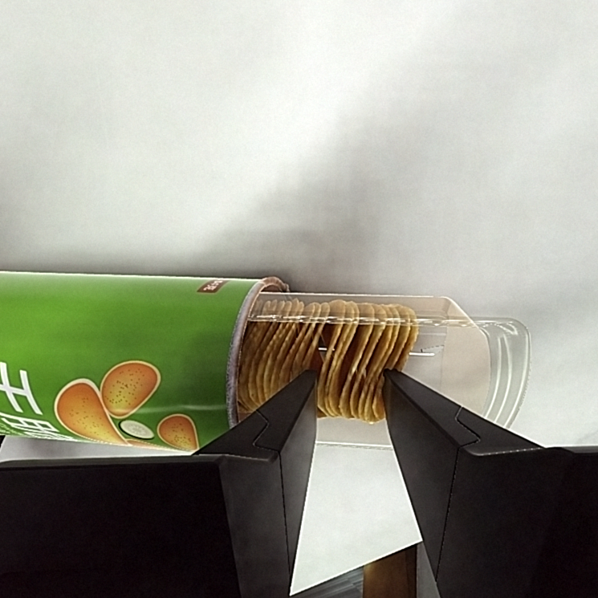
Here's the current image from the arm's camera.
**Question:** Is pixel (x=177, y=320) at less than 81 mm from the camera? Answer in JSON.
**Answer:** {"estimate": false}

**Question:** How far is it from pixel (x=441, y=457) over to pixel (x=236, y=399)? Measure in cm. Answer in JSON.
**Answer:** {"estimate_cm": 5.7}

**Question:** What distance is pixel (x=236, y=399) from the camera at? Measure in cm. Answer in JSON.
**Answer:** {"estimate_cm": 9.0}

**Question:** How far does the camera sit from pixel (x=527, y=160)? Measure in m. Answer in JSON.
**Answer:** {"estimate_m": 0.114}

